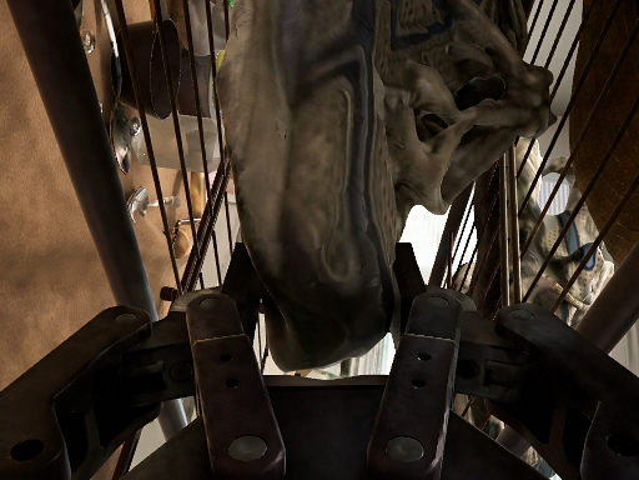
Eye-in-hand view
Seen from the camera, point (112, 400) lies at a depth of 6.4 inches.
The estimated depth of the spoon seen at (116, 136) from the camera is 23.2 inches.
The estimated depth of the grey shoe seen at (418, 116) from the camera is 9.2 inches.
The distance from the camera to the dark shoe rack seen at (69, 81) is 6.7 inches.
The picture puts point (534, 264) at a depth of 17.7 inches.
